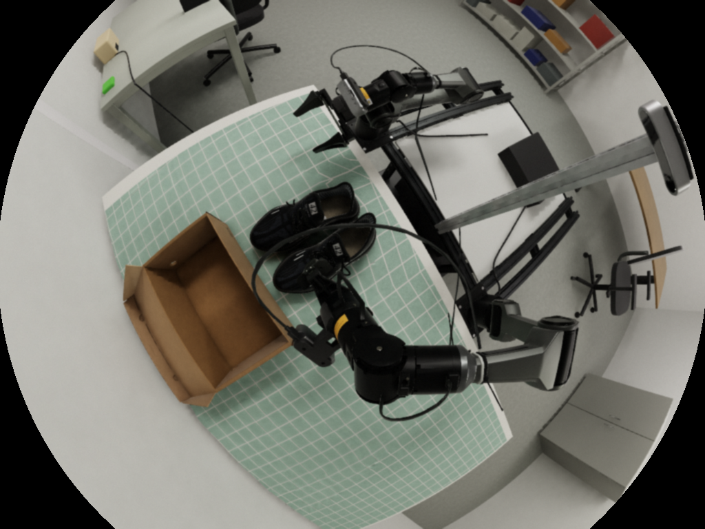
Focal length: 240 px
Prompt: If I drew a straight line from the brown cardboard shoe box at <188, 306> to the spot at <248, 182>, how long would it be in centimetres? Leave out the unit.
Response: 35.1

Prompt: Is the spot at <292, 76> farther from the camera than the brown cardboard shoe box at <188, 306>, or is it the other way around?
Response: spot at <292, 76>

Prompt: Report the depth value at the spot at <454, 452>. Use centimetres. Leave out the unit.
Response: 61.3

Prompt: distance from camera to the spot at <310, 508> in centimetres? Leave out the unit.
Response: 54.2

Prompt: please estimate depth for the spot at <230, 129>
Use centimetres. Leave out the unit.
Response: 56.4

Prompt: Which of these two is further from the camera: the spot at <467, 184>, the spot at <309, 378>?
Response: spot at <467, 184>

Prompt: Say the depth of the spot at <248, 182>. Use centimetres. Leave out the unit.
Response: 56.7

